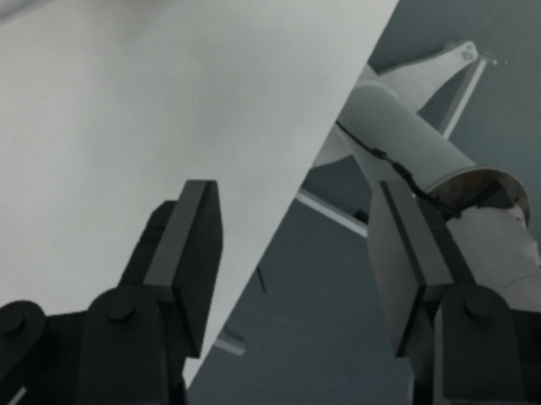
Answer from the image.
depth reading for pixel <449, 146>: 25.2 inches.
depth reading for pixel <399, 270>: 2.9 inches.
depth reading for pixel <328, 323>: 65.7 inches.
